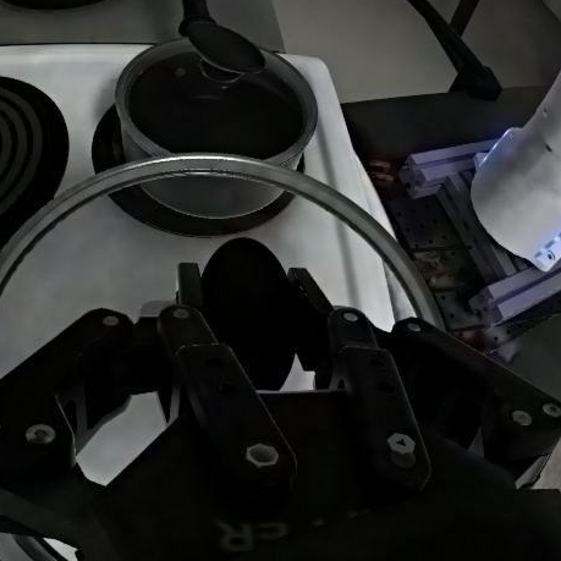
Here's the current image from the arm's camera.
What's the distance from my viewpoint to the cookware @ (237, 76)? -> Somewhere near 295mm.
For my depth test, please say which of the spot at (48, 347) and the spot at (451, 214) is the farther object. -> Probably the spot at (451, 214).
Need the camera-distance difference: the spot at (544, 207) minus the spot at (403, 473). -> 416mm farther.
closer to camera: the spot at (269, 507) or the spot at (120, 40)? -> The spot at (269, 507), it seems.
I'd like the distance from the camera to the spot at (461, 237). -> Maybe 623mm.
